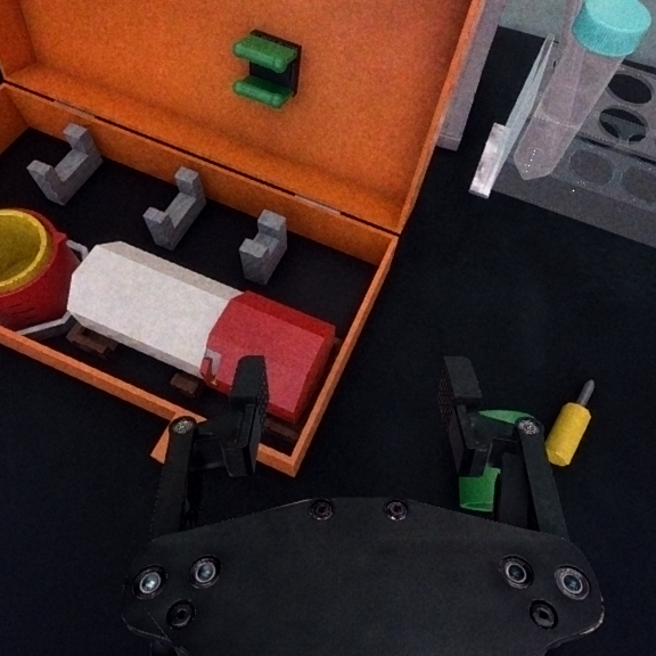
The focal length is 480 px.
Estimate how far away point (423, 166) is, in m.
0.250
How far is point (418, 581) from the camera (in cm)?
9.1
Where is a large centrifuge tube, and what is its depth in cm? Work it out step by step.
Position in the image: (581, 79)
Edge pixels: (562, 119), (595, 52)
Apparent size = √((595 − 562)² + (119 − 52)²) = 75 px
True size ≈ 3.9 cm
Depth = focal length × true size ÷ apparent size = 480 × 3.9 ÷ 75 = 25.0 cm
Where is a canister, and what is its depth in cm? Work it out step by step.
Position in the image: (125, 293)
Edge pixels: (74, 272), (210, 331)
Apparent size = √((210 − 74)² + (331 − 272)²) = 148 px
True size ≈ 7.5 cm
Depth = focal length × true size ÷ apparent size = 480 × 7.5 ÷ 148 = 24.3 cm
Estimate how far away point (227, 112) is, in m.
0.300
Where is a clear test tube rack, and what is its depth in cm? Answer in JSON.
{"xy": [592, 171], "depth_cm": 35.3}
